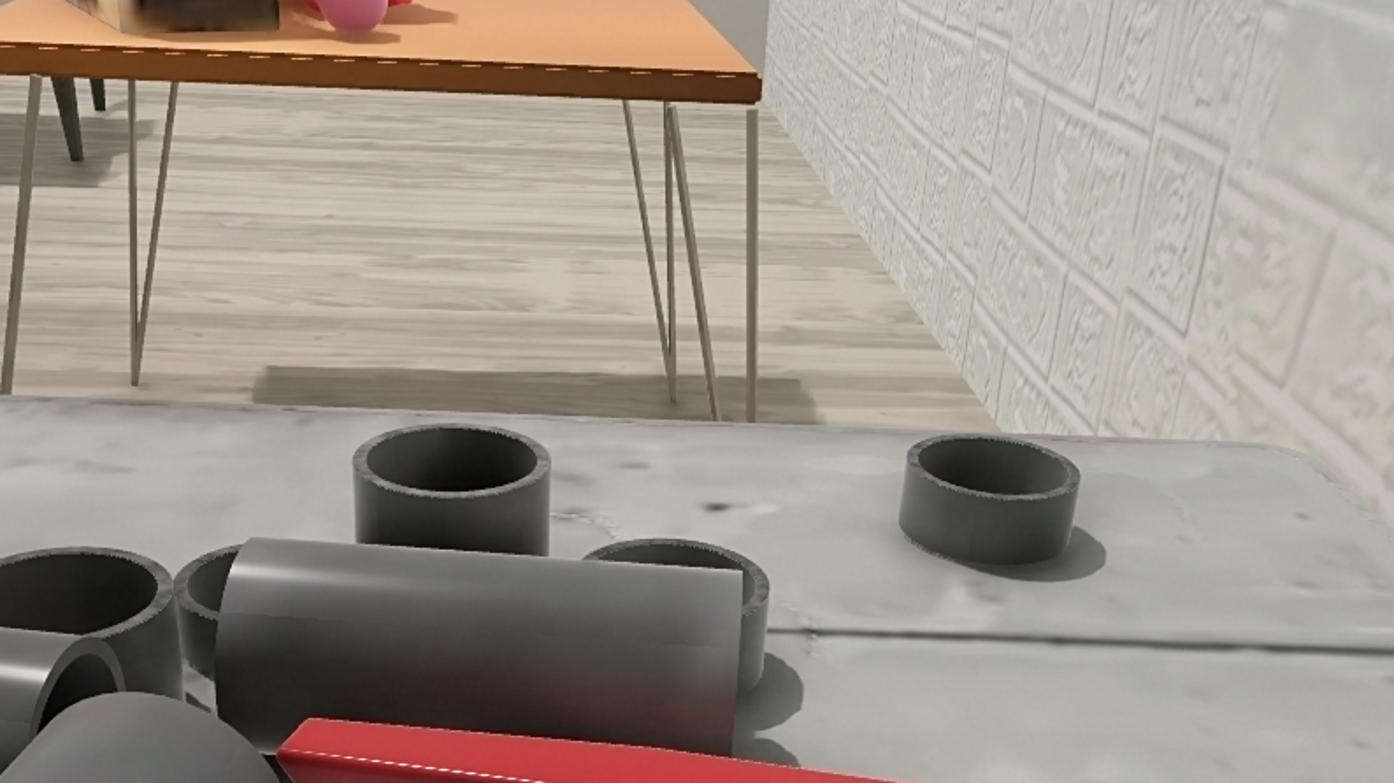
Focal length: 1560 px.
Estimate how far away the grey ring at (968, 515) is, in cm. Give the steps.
Real span ≈ 2.7 cm
Opposite edges: (902, 485), (1074, 513)
Span in pixels = √((1074 − 902)² + (513 − 485)²) = 174 px
Distance from the camera = focal length × real span / span in pixels = 1560 × 2.7 / 174 = 24.2 cm
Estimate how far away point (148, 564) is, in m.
0.189
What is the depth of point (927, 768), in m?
0.188
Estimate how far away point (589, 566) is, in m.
0.175
